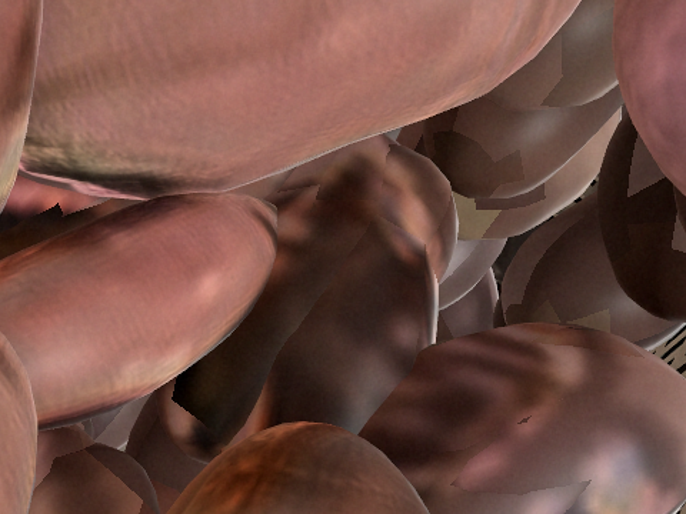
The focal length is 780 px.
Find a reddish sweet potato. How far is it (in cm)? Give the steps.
Pixel: (147, 316)
Opposite edges: (95, 219), (169, 381)
Size in pixels = sqrt((169 - 95)**2 + (381 - 219)**2) = 178 px
Real size ~ 3.4 cm
Depth = focal length * real size / size in pixels = 780 * 3.4 / 178 = 14.9 cm
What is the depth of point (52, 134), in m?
0.153
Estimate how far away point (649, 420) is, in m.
0.172
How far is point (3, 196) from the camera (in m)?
0.132
